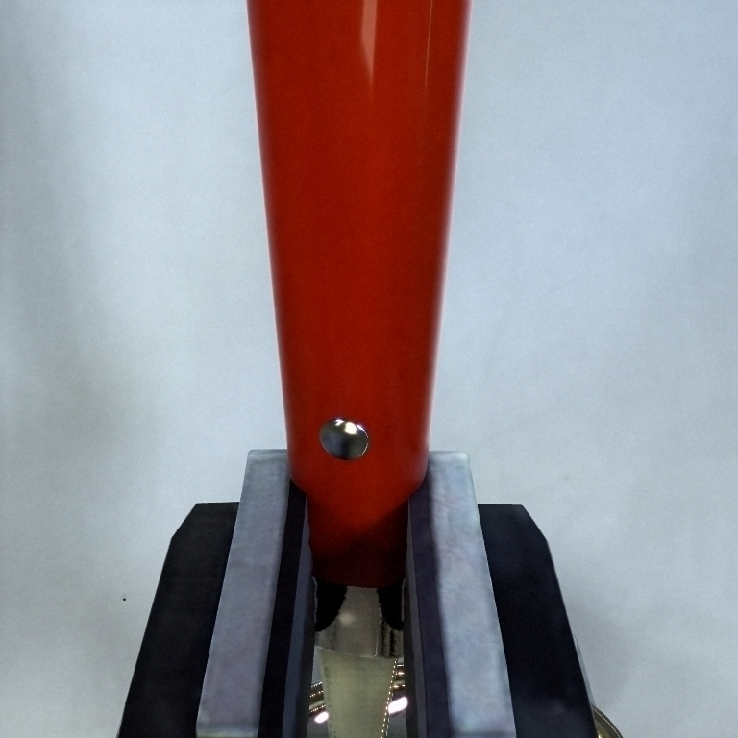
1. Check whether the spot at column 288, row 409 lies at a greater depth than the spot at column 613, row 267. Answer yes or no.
No
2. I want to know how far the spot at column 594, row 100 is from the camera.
Somewhere near 161 mm.
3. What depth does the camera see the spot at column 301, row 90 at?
63 mm or so.
